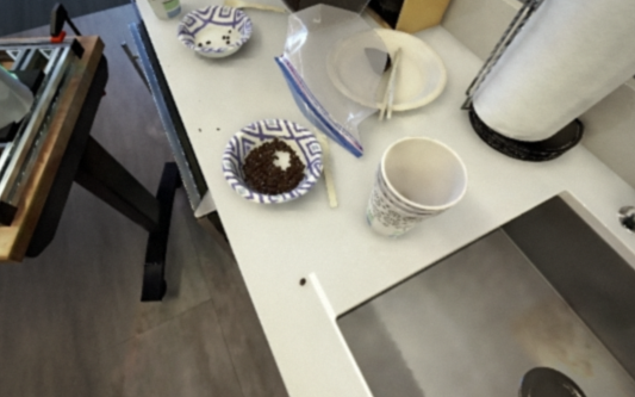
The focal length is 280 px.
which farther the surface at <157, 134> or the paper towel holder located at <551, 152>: The surface at <157, 134>.
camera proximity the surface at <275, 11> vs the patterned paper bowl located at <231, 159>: The patterned paper bowl located at <231, 159>.
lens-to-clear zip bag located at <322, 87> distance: 46.4 cm.
